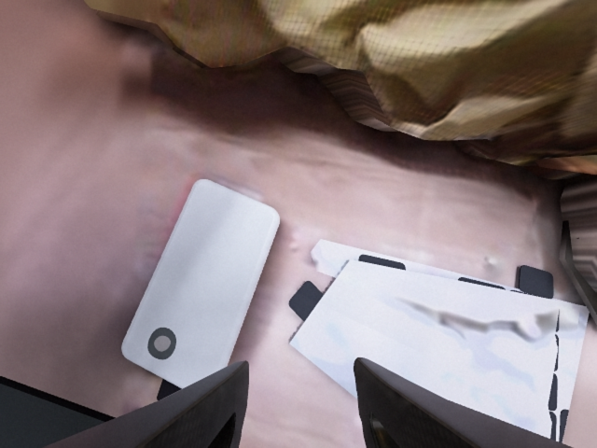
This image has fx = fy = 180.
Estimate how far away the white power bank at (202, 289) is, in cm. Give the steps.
Actual span: about 15.9 cm
Edges: (159, 387), (245, 196)
Apparent span = sqrt((245 - 159)^2 + (387 - 196)^2) = 209 px
Depth = focal length * actual span / apparent span = 180 * 15.9 / 209 = 13.7 cm
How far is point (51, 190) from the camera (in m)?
0.173
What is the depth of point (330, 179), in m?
0.170
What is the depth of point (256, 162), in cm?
17.4
